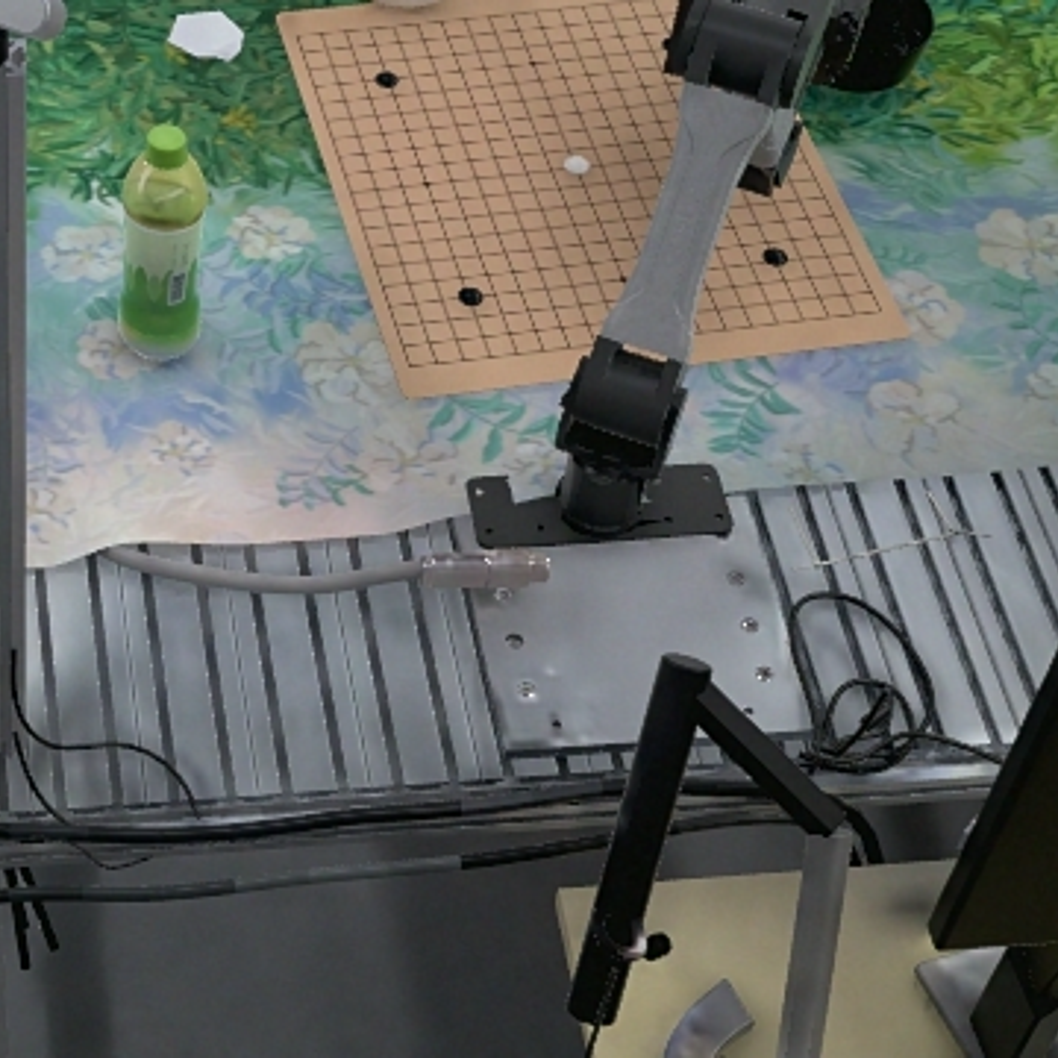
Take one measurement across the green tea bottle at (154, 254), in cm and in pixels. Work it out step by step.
True size ≈ 5.9 cm
Endpoints: (123, 253), (199, 257)
Size in the image = √((199 − 123)² + (257 − 253)²) = 76 px
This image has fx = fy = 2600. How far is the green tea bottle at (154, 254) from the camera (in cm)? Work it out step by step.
Depth = focal length × true size ÷ size in the image = 2600 × 5.9 ÷ 76 = 201.8 cm
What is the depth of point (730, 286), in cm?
217.6
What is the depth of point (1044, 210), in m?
2.251
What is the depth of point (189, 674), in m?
1.898
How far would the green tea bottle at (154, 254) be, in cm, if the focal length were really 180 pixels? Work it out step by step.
Depth = focal length × true size ÷ size in the image = 180 × 5.9 ÷ 76 = 14.0 cm
